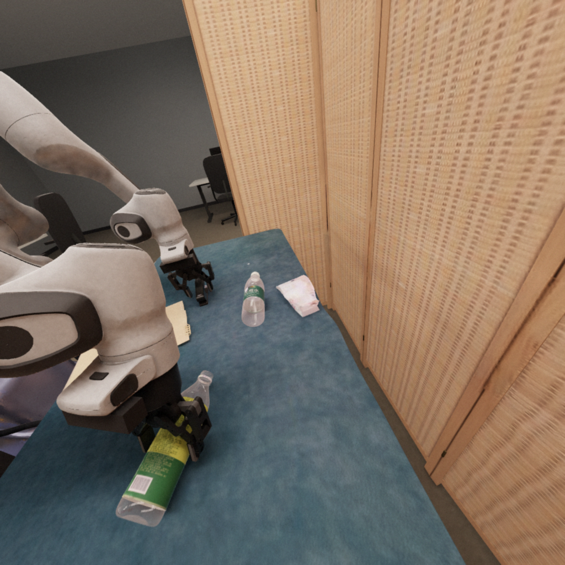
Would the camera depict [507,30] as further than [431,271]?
No

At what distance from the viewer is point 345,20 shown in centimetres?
63.2

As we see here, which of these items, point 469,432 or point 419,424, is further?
point 419,424

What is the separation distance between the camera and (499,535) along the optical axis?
58.2 centimetres

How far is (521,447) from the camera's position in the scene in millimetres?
445

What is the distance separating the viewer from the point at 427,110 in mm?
444

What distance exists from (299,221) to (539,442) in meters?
1.128

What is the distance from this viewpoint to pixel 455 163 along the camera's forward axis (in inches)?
16.46

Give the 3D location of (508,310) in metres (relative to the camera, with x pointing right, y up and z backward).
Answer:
(0.418, -0.051, -0.391)

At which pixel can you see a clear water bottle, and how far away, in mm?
[251, 299], 579 mm

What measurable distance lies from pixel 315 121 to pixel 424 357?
1.077 metres

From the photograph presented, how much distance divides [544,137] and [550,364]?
0.355 metres

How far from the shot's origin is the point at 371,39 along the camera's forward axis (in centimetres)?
54.1

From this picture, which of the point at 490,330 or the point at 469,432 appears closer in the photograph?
the point at 490,330

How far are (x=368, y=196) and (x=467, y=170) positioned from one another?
346 millimetres

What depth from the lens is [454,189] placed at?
1.424ft

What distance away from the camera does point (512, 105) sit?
315mm

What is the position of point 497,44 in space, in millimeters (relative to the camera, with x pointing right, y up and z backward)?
(319, 352, -313)
